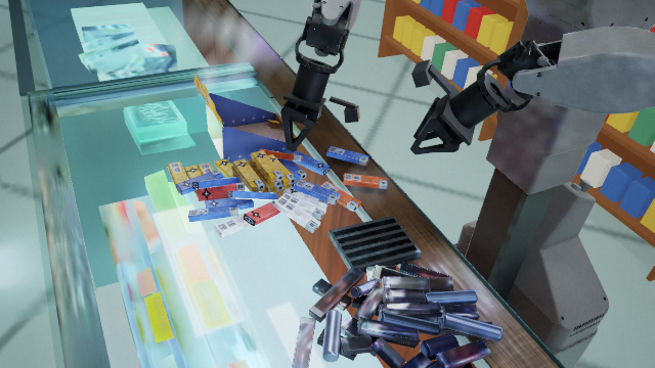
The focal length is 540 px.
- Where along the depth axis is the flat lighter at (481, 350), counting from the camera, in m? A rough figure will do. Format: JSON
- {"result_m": 0.70}
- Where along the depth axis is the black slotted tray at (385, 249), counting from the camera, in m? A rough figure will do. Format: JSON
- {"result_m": 0.86}
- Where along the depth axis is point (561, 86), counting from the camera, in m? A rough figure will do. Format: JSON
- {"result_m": 0.72}
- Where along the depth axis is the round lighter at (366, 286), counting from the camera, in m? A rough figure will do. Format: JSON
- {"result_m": 0.78}
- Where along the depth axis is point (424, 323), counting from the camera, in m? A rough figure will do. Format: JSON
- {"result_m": 0.74}
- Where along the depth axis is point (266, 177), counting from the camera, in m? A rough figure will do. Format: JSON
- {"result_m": 0.95}
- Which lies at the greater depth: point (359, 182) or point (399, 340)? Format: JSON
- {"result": "point (359, 182)"}
